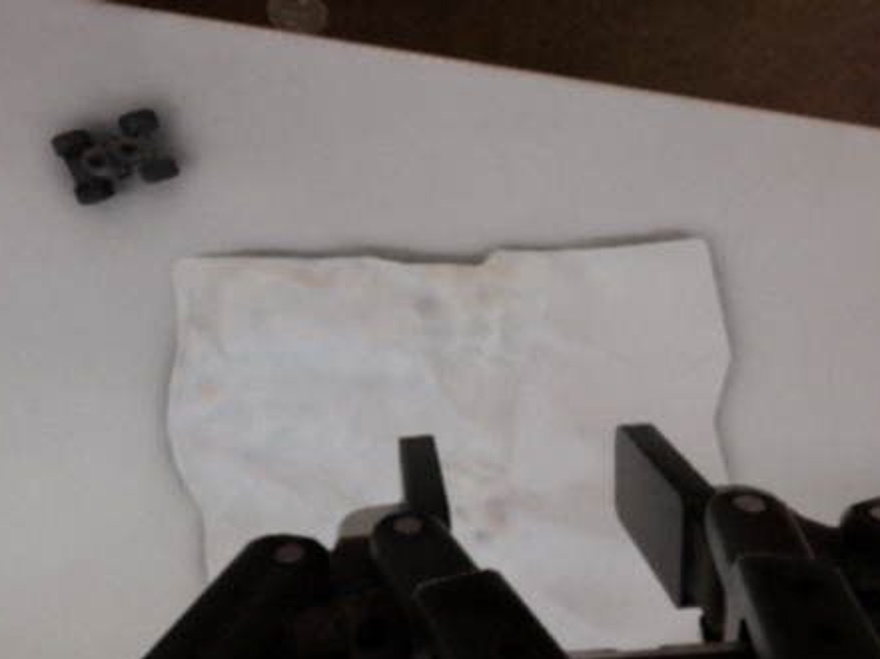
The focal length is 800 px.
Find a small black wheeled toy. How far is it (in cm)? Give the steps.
Position in the image: (88, 190)
Edges: (70, 171), (159, 142)
Apparent size = sqrt((159 - 70)^2 + (171 - 142)^2) = 94 px
Real size: about 3.2 cm
Depth = focal length * real size / apparent size = 800 * 3.2 / 94 = 27.2 cm
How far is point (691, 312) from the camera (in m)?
0.29
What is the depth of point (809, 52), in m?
1.10
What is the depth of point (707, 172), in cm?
28.9
